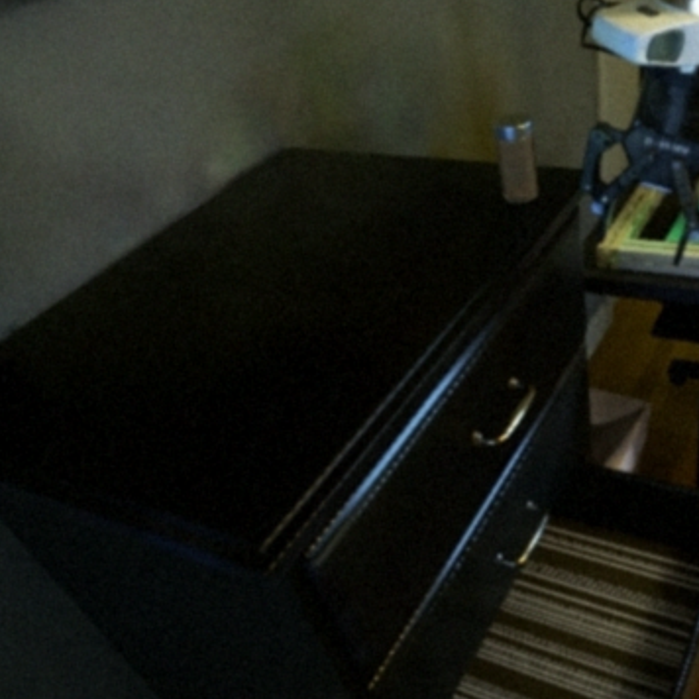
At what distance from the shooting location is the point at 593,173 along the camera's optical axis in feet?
2.23

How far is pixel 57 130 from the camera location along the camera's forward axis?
94.9 cm

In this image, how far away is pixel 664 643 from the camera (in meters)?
1.01

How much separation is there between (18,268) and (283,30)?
0.53 m

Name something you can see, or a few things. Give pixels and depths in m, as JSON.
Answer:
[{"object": "glass shaker", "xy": [519, 191], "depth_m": 0.889}]

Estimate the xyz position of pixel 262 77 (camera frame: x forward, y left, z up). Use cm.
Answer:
(117.5, 10.5, 37.7)

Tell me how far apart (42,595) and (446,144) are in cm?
111.2

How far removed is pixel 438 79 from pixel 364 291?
0.87 meters

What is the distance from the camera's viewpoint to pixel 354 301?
0.81 meters

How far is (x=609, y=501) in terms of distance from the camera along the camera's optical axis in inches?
45.99

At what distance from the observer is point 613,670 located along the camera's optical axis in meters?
1.00

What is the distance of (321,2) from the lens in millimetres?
1249

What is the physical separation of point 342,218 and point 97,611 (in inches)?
22.40

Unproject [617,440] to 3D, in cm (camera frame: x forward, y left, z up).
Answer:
(160.4, -61.8, -20.9)

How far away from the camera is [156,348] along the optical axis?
0.82 metres
